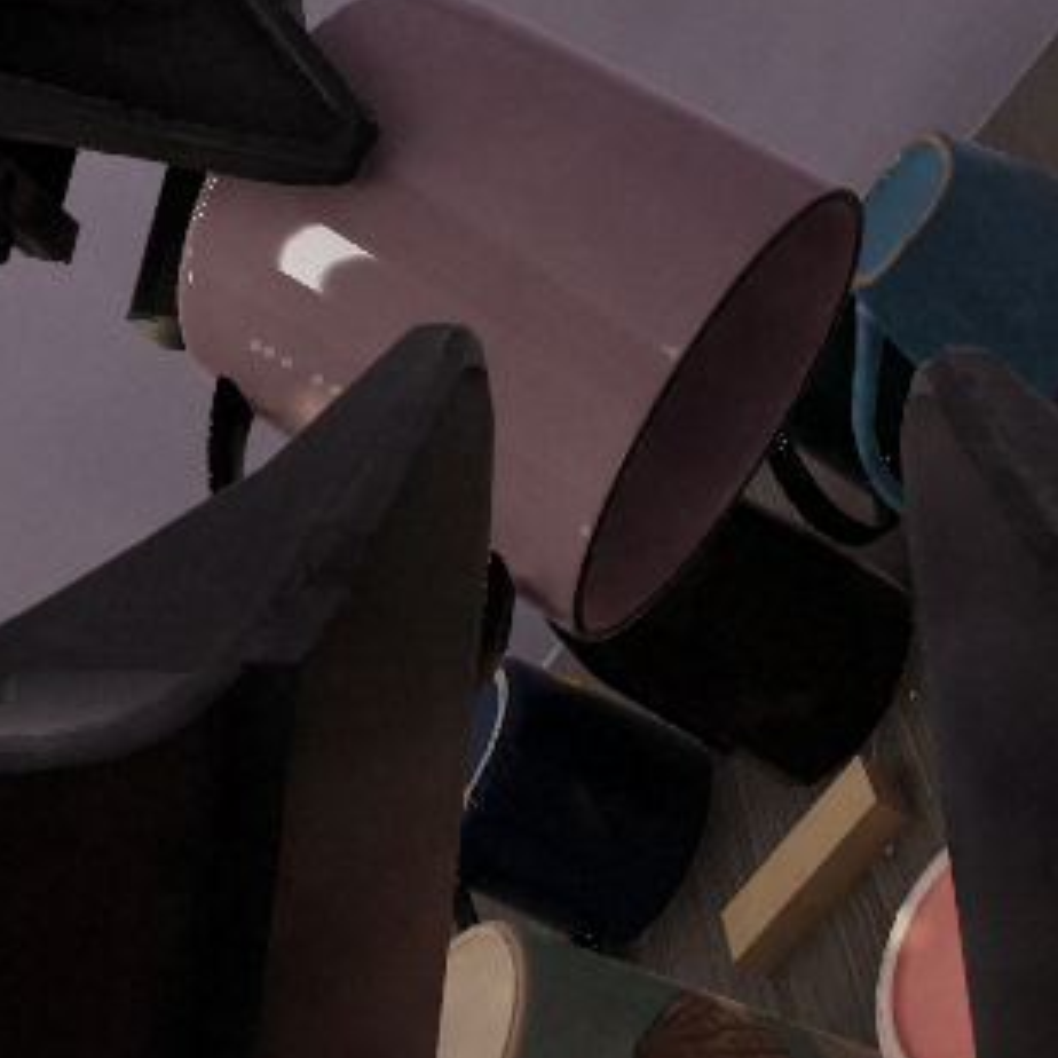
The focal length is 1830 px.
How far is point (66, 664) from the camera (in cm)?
7.9
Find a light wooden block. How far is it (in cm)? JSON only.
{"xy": [867, 808], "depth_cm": 56.5}
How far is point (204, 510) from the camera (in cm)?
10.2
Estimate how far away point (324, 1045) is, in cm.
9.0
